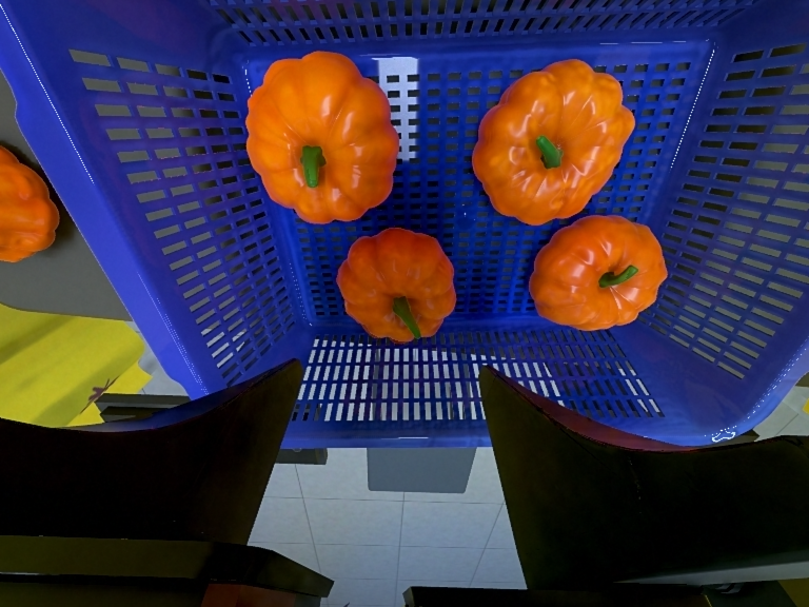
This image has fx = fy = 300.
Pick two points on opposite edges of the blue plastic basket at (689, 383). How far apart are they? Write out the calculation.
True span ≈ 23.9 cm
Edge pixels: (404, 16), (404, 447)
Span in pixels = 447 - 16 = 431 px
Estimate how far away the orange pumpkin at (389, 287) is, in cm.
20.5
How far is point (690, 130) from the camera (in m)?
0.18
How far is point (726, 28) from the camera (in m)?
0.16
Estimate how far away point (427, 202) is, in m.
0.21
